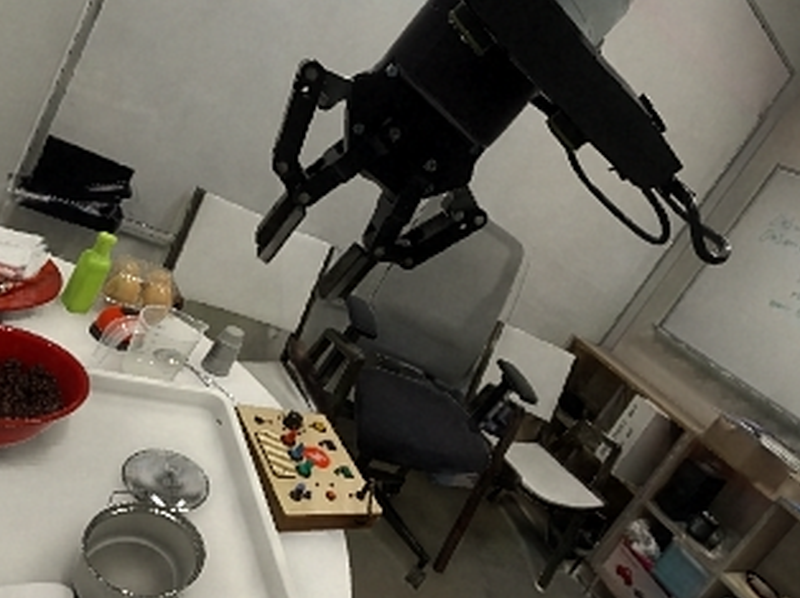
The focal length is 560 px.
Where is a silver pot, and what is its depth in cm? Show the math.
Position in the image: (141, 561)
Endpoints: (83, 536), (193, 580)
Apparent span = sqrt((193 - 83)**2 + (580 - 536)**2) = 118 px
Actual span ~ 9.5 cm
Distance from the camera = focal length * actual span / apparent span = 560 * 9.5 / 118 = 45.1 cm
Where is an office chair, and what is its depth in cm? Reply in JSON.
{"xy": [470, 301], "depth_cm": 194.8}
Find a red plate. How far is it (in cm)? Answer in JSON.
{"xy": [24, 299], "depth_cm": 72.1}
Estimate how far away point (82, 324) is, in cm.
77.3
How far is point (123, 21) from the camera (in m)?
1.328
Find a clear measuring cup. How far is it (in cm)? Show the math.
Position in the image: (156, 352)
Endpoints: (109, 323), (185, 361)
Apparent span = sqrt((185 - 109)**2 + (361 - 323)**2) = 85 px
Actual span ~ 10.1 cm
Distance from the camera = focal length * actual span / apparent span = 560 * 10.1 / 85 = 66.5 cm
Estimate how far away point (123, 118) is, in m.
1.421
